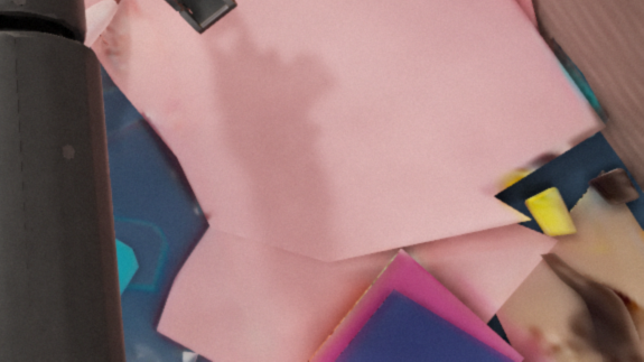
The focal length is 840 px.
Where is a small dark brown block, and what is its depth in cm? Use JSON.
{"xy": [617, 179], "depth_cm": 67.7}
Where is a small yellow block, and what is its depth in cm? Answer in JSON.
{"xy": [541, 210], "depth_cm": 67.1}
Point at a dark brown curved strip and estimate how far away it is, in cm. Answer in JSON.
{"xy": [607, 326], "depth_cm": 66.8}
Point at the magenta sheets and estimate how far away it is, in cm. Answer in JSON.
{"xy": [427, 288], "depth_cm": 65.1}
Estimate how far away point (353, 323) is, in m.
0.645
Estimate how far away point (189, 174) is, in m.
0.674
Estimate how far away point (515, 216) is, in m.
0.663
